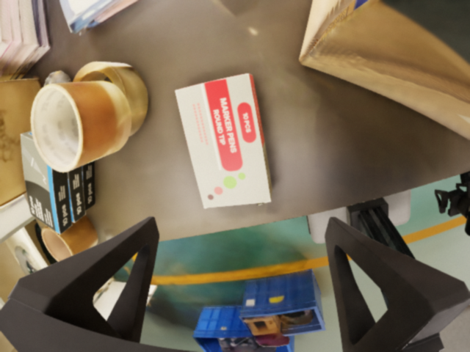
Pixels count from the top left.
in-plane offset from the tool axis to the tape roll at (60, 136)	Left: 20.3 cm and up: 1.1 cm
in-plane offset from the tool axis to the notebook at (26, 23)	Left: 32.7 cm and up: 17.7 cm
in-plane offset from the tool axis to pixel (84, 13)	Left: 19.4 cm and up: 15.2 cm
